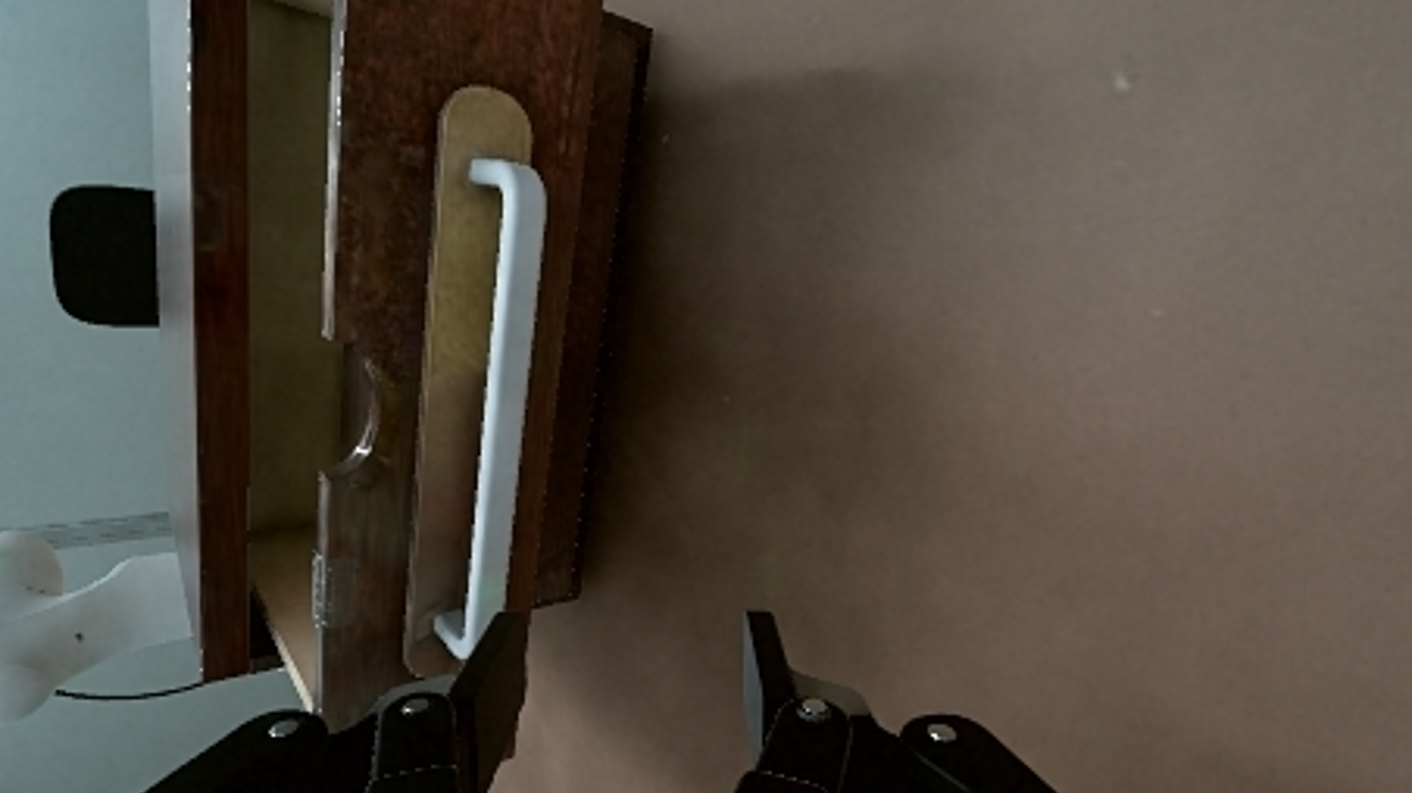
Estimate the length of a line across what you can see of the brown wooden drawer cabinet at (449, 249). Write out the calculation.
Real span: about 25.6 cm
Edges: (156, 260), (624, 244)
Apparent span = sqrt((624 - 156)^2 + (260 - 244)^2) = 468 px
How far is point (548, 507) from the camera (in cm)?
41.7
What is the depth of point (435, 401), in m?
0.228
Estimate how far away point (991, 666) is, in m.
0.245
